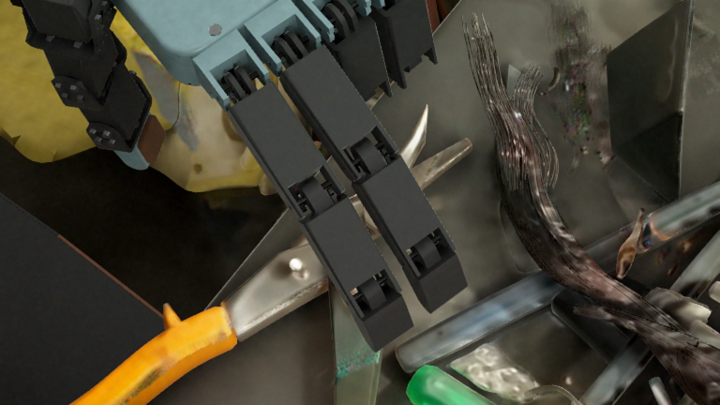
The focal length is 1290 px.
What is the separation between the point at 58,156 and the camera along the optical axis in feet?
4.569

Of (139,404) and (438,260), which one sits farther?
(139,404)

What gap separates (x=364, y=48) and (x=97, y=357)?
2.471 ft

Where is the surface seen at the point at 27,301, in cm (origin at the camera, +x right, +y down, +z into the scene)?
(-31.9, 9.5, 123.5)

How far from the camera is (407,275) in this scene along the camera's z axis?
535 millimetres

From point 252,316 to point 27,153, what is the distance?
0.827m

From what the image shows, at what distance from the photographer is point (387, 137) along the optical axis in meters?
0.506

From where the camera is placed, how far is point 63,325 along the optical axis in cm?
122.3

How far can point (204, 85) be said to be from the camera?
517 millimetres

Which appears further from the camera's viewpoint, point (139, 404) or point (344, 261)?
point (139, 404)

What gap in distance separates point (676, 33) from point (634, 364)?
0.161 m

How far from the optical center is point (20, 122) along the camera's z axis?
139.5 cm

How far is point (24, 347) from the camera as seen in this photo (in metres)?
1.215

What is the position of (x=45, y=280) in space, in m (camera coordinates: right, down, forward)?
(-0.304, 0.076, 1.244)

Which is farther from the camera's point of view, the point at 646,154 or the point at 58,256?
the point at 58,256

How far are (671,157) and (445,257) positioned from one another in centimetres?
16.3

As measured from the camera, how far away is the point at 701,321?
24.19 inches
